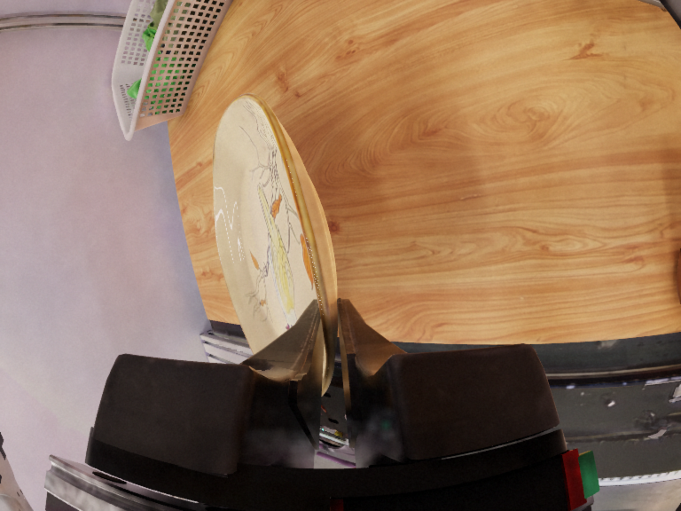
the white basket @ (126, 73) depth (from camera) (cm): 42.5
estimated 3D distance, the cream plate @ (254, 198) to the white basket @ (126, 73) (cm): 54.3
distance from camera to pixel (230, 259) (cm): 27.2
